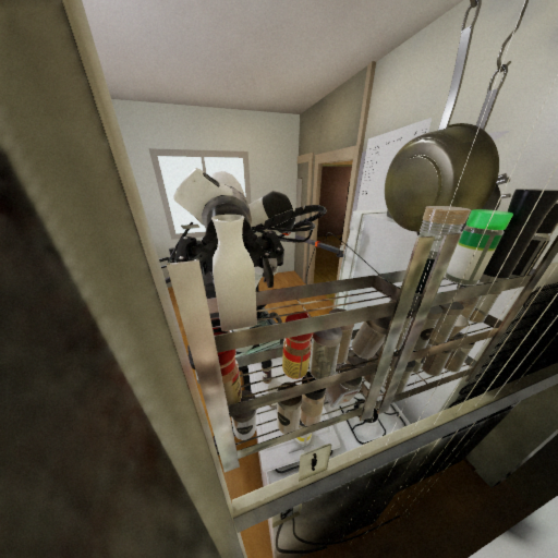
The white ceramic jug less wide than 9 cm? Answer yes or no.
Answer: yes
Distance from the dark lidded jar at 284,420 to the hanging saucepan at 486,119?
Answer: 76.9 cm
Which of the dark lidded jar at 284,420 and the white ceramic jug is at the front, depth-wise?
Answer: the white ceramic jug
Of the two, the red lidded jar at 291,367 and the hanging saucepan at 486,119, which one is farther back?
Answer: the hanging saucepan
